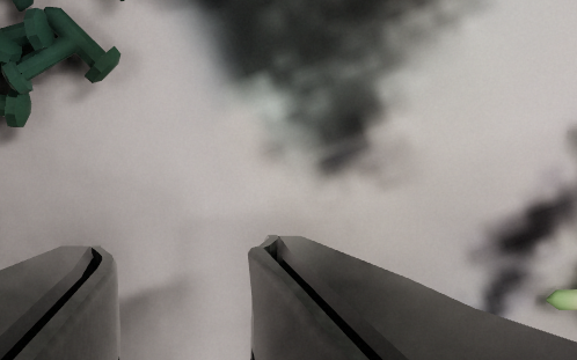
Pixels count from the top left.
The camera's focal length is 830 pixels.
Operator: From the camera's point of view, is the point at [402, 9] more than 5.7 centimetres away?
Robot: Yep
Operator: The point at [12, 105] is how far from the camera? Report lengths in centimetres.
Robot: About 8.5 centimetres
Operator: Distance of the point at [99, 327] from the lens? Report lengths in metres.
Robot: About 0.053 metres
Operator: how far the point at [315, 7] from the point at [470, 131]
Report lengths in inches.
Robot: About 0.9 inches
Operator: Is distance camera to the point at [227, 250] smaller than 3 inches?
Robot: Nope
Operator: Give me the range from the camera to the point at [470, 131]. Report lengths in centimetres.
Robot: About 9.5 centimetres
